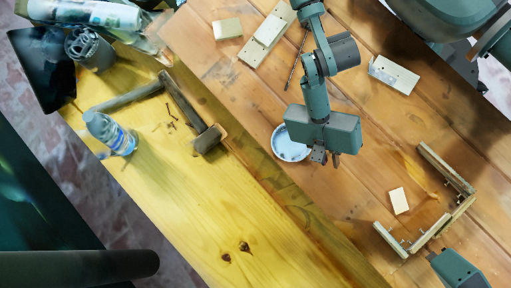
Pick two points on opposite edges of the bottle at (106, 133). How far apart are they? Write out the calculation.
True size ~ 6.3 cm
Endpoints: (100, 141), (116, 121)
Size in pixels = sqrt((116 - 100)**2 + (141 - 121)**2) = 26 px
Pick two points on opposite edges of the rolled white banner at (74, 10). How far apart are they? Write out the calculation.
True size ~ 32.1 cm
Endpoints: (27, 6), (142, 18)
Size in pixels = sqrt((142 - 27)**2 + (18 - 6)**2) = 116 px
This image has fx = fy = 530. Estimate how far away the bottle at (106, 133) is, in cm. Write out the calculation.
Distance from the camera = focal length * true size / size in pixels = 530 * 6.3 / 26 = 128.4 cm
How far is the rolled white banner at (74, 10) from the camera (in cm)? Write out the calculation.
Distance from the camera = focal length * true size / size in pixels = 530 * 32.1 / 116 = 146.7 cm
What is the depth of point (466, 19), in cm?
100.0
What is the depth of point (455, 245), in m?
1.168
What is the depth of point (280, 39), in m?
1.317
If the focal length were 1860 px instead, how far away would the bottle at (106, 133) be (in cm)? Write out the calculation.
Distance from the camera = focal length * true size / size in pixels = 1860 * 6.3 / 26 = 450.7 cm
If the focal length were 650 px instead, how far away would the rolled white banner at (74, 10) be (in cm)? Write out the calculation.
Distance from the camera = focal length * true size / size in pixels = 650 * 32.1 / 116 = 179.9 cm
